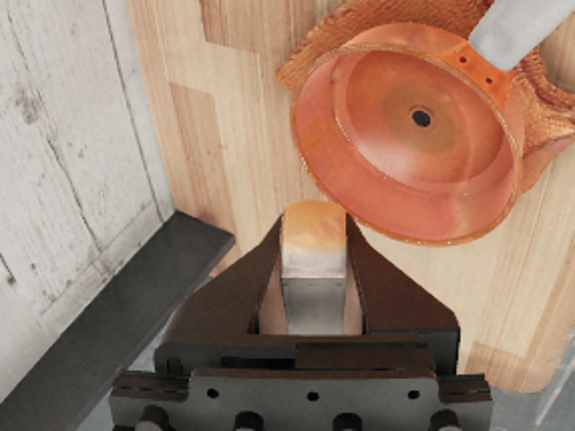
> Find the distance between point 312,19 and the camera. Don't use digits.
twenty-four centimetres
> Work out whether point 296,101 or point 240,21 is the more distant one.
point 240,21
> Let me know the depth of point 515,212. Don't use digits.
twenty-five centimetres
